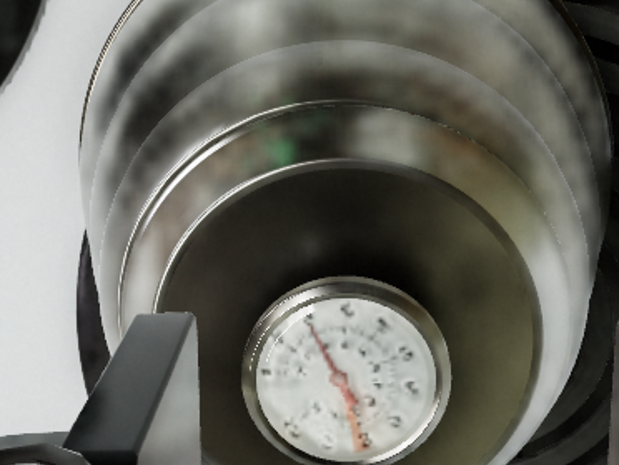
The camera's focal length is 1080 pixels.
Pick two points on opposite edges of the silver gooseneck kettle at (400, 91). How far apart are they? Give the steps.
Real size ≈ 12.5 cm
Endpoints: (99, 54), (610, 118)
Size in the image = √((610 − 99)² + (118 − 54)²) = 515 px
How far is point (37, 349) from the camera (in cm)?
32.5
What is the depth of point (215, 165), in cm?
19.1
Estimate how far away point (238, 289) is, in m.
0.192
